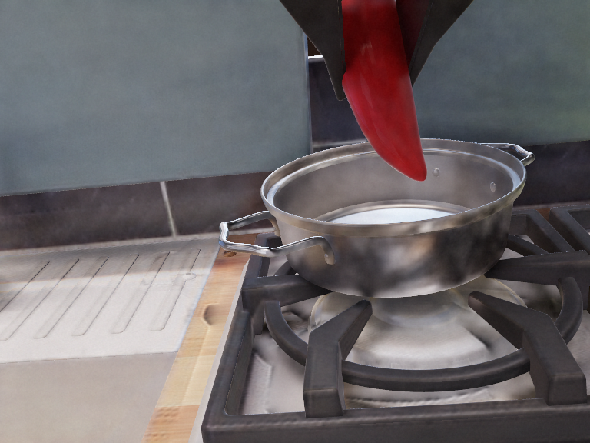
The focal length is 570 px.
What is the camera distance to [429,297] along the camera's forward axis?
0.21 m

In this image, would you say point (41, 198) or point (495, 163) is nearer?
point (495, 163)

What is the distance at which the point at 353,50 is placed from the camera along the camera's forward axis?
196mm

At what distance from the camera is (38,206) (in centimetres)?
34.0

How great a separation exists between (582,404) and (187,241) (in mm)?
238

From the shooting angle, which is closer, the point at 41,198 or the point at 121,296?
the point at 121,296

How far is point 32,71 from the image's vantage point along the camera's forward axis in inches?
10.52

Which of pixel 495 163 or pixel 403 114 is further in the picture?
pixel 495 163

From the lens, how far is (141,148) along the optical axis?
0.944 feet

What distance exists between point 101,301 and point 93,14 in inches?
5.26

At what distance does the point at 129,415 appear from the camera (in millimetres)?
250

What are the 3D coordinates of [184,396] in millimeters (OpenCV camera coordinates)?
(-40, 64, 207)

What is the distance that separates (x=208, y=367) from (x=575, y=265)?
140 millimetres

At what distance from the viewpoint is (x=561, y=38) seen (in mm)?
251

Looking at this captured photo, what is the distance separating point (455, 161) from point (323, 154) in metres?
0.06

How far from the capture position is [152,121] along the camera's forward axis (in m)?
0.28

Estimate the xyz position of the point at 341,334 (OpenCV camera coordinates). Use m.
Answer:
(0.014, 0.035, 0.177)
